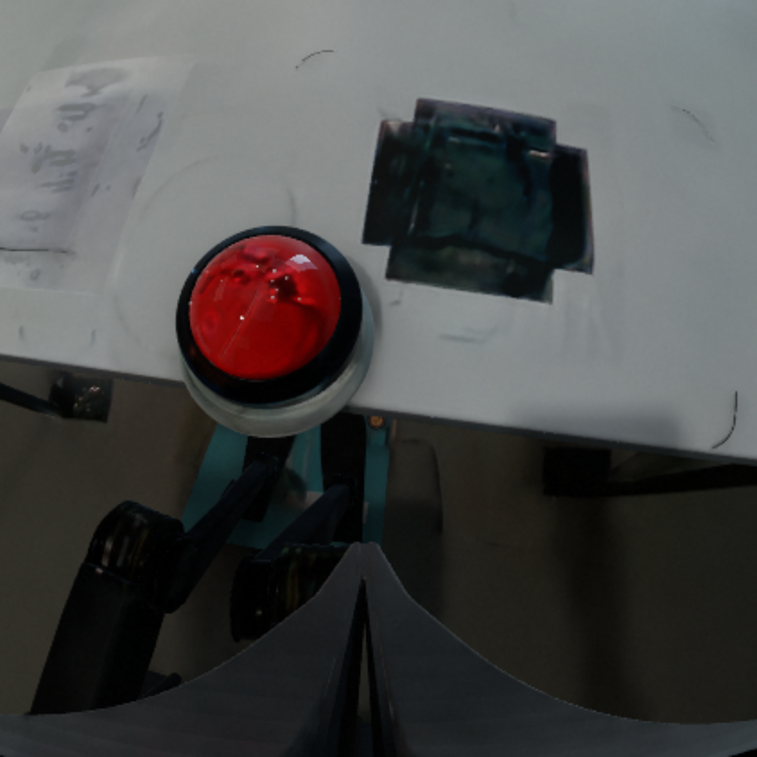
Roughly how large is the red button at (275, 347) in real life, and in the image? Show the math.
True size: about 11.5 cm
Edges: (275, 226), (275, 437)
Size in the image = 437 - 226 = 211 px
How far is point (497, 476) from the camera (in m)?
1.020
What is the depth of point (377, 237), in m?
0.317
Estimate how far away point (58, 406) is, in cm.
104.9
